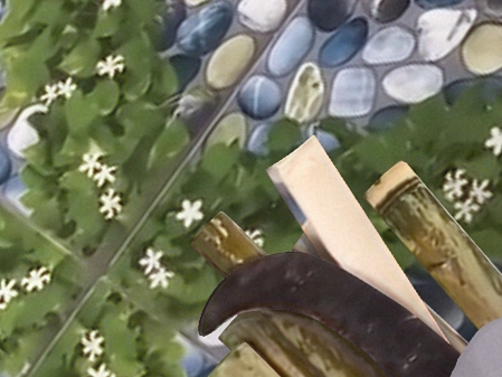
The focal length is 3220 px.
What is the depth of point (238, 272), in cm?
210.5
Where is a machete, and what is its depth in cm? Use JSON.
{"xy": [286, 282], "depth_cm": 208.7}
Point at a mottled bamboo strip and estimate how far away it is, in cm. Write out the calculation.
Location: (394, 192)
Edge pixels: (453, 300), (494, 265)
Apparent span = √((494 − 453)² + (300 − 265)²) = 54 px
Physical span ≈ 3.4 cm
Depth = focal length × physical span ÷ apparent span = 3220 × 3.4 ÷ 54 = 202.7 cm
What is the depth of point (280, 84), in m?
2.488
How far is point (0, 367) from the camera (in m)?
2.508
